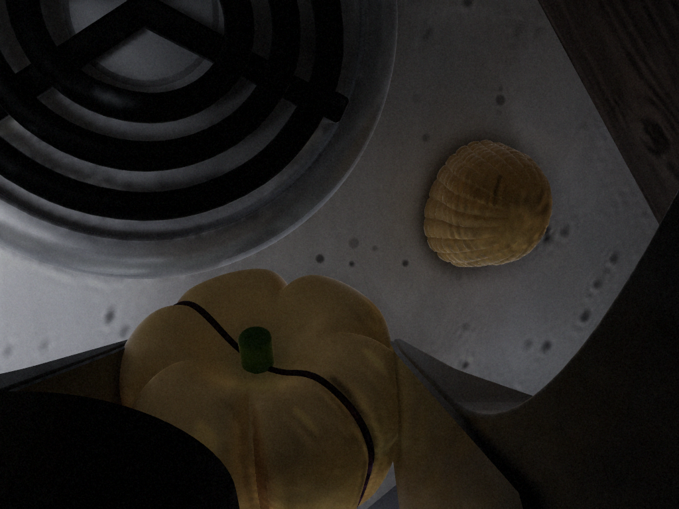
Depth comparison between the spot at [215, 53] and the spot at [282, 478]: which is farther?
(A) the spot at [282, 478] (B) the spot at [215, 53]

(B) the spot at [215, 53]

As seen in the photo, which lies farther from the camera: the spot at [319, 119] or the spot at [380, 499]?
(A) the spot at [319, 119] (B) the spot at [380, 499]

(B) the spot at [380, 499]

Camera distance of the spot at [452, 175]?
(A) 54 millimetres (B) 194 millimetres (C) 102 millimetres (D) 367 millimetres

(B) 194 millimetres

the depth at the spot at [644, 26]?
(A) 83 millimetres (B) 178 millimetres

(B) 178 millimetres

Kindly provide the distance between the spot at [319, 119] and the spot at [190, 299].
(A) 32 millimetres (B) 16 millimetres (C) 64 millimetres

(C) 64 millimetres

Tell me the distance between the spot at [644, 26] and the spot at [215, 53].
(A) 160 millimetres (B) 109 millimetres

(B) 109 millimetres

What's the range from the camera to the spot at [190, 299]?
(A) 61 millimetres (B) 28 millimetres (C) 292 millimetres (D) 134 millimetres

(D) 134 millimetres

